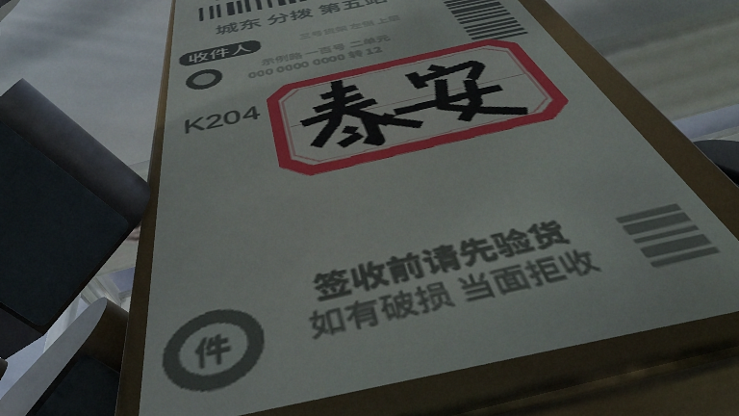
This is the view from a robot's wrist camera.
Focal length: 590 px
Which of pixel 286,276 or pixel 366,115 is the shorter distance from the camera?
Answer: Pixel 286,276.
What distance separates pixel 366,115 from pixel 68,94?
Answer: 10.4 inches.
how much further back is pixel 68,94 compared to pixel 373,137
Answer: 8.4 inches.
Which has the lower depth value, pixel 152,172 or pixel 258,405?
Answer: Pixel 258,405.
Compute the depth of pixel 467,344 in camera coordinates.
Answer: 2.6 inches.
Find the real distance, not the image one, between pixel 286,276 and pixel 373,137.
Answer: 1.2 inches.
